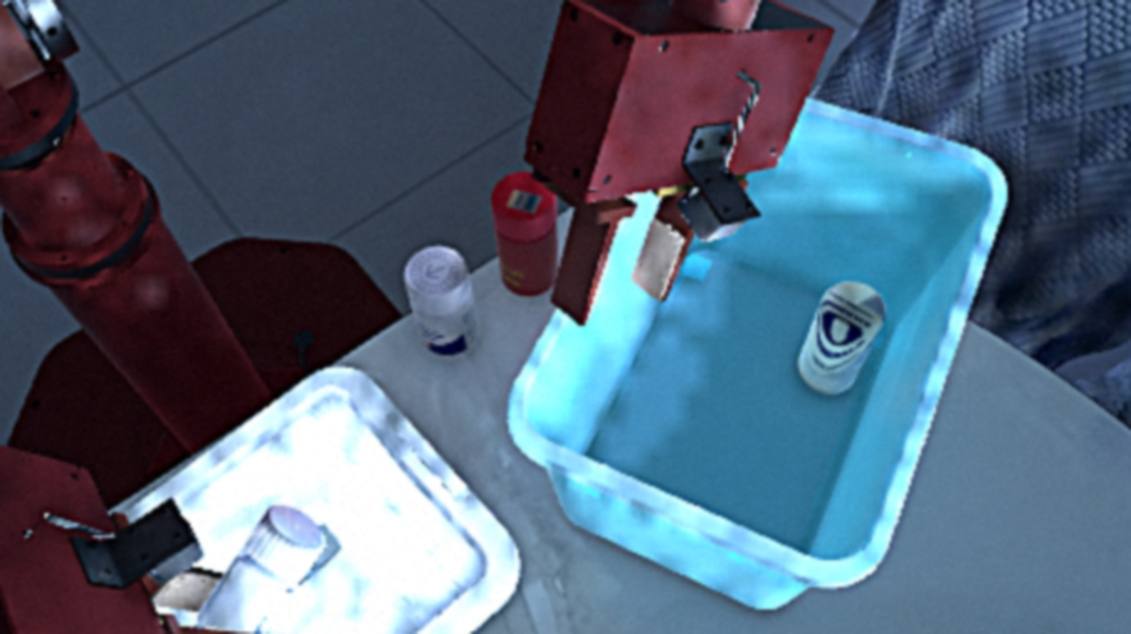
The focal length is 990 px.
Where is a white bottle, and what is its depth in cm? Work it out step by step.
Pixel: (282, 531)
Endpoints: (234, 558), (291, 596)
Size in pixels = sqrt((291 - 234)^2 + (596 - 558)^2) = 69 px
Real size ≈ 3.3 cm
Distance = focal length * real size / size in pixels = 990 * 3.3 / 69 = 47.3 cm
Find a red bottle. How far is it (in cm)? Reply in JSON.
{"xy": [517, 262], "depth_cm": 75.4}
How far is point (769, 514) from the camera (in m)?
0.691
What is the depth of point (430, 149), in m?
1.864
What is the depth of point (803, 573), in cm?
50.2
